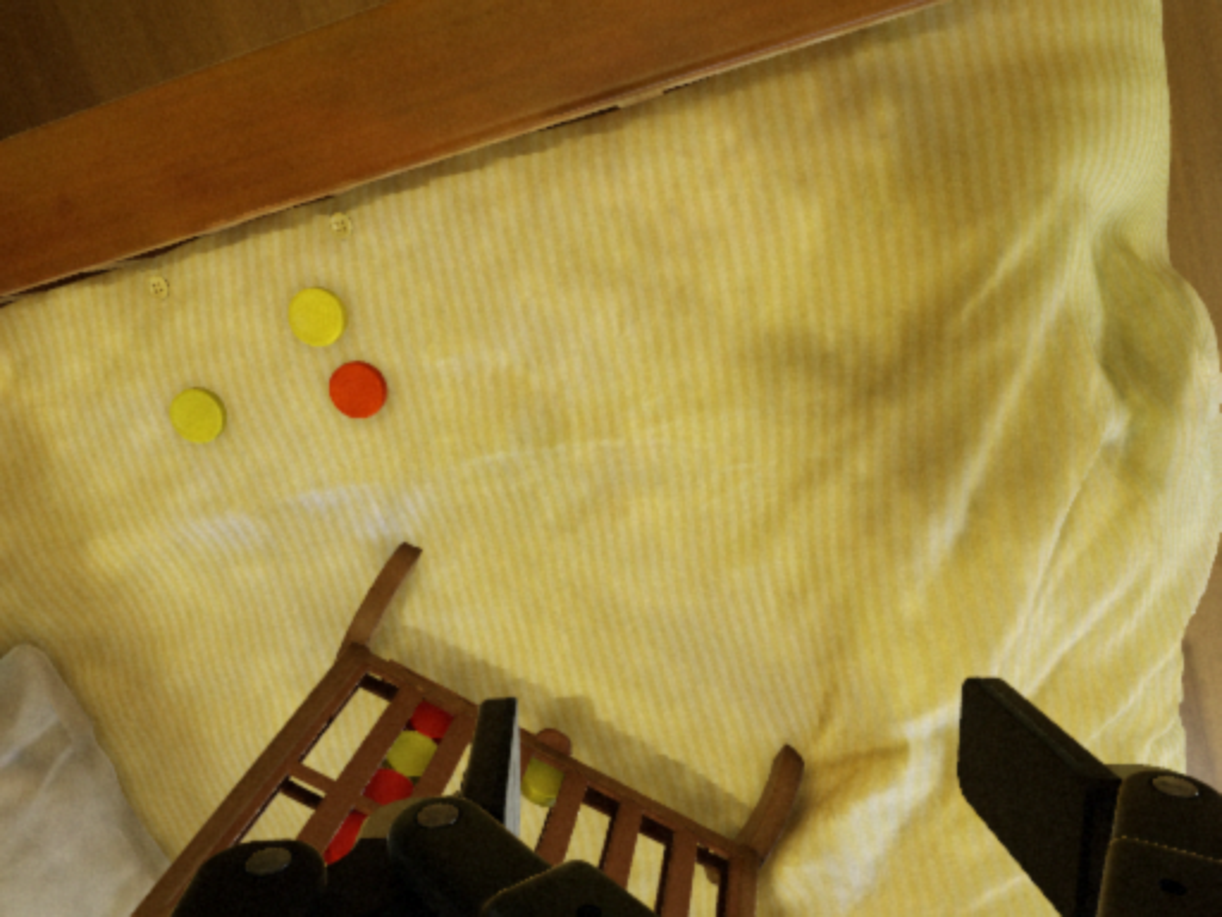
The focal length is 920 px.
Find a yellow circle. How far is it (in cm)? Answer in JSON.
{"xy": [313, 325], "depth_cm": 50.1}
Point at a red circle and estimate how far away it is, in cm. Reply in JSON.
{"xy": [359, 388], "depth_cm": 50.8}
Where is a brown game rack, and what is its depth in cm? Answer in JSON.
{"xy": [287, 753], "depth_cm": 44.2}
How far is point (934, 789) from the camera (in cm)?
49.2
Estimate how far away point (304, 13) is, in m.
1.25
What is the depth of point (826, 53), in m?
0.43
